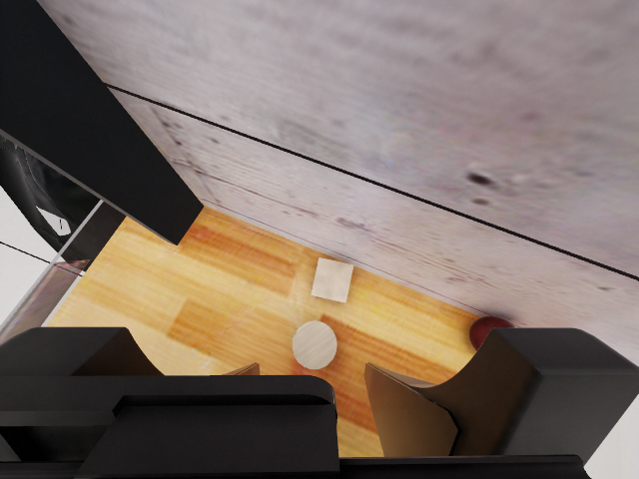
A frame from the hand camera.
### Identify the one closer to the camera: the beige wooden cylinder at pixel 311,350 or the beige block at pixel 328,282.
That's the beige wooden cylinder.

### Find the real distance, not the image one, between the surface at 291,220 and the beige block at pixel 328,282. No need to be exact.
Roughly 6 centimetres.

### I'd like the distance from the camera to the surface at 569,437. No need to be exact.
Depth: 5 centimetres.

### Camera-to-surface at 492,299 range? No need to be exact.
About 16 centimetres from the camera.

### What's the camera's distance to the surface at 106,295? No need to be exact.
It's 20 centimetres away.

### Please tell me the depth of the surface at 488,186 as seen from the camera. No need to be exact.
That's 8 centimetres.

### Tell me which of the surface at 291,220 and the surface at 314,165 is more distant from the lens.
That's the surface at 291,220.

